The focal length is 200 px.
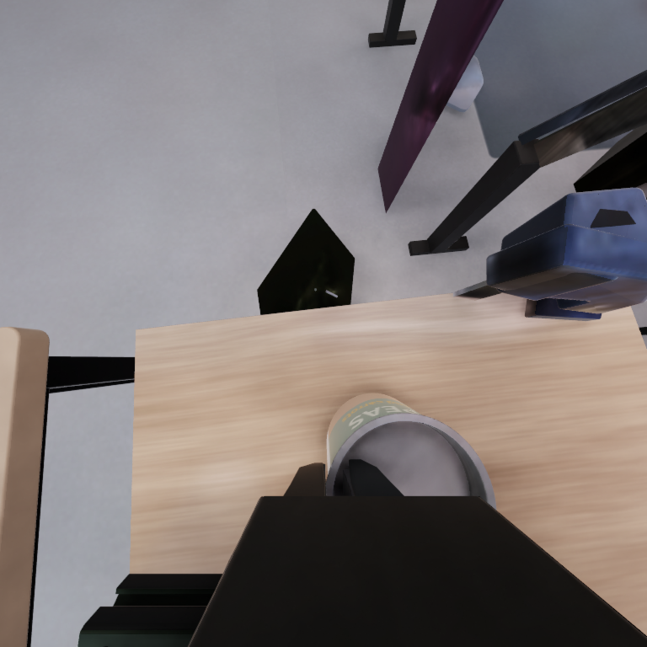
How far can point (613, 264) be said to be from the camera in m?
0.09

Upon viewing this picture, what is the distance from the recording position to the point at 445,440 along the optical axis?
91 mm

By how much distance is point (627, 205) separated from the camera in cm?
9.9

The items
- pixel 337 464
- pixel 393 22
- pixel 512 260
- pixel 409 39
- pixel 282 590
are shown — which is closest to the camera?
pixel 282 590

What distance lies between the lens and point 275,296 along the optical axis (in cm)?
67.8

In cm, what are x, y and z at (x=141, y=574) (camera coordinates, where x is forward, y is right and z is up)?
(4.8, -4.3, -5.9)

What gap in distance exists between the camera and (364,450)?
0.296 feet

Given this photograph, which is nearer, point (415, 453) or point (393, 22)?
point (415, 453)

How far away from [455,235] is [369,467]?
0.94 meters

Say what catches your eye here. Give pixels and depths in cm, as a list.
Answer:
- blue clamp (606,250): 9.1 cm

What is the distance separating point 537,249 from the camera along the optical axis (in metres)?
0.10

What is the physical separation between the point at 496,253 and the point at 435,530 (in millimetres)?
145

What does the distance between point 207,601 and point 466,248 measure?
115.7 centimetres

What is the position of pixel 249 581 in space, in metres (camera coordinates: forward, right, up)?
(0.015, -0.005, -0.019)

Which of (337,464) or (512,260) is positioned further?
(512,260)

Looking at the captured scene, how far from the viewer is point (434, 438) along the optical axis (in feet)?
0.30

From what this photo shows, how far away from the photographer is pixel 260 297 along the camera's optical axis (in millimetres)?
677

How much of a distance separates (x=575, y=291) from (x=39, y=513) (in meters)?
0.50
